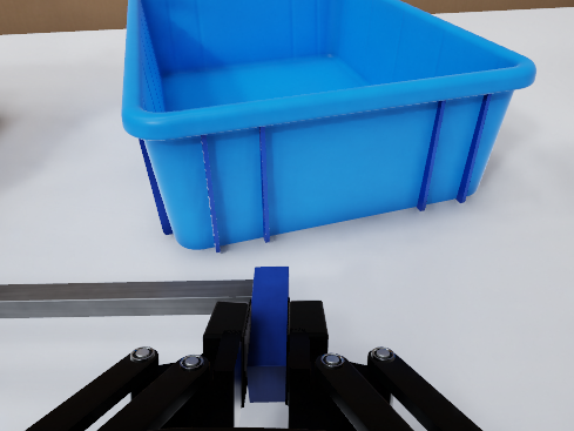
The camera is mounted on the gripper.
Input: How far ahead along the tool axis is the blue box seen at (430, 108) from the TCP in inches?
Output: 3.3
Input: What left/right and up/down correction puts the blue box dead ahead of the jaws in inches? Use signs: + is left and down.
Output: (-2.5, -1.9)
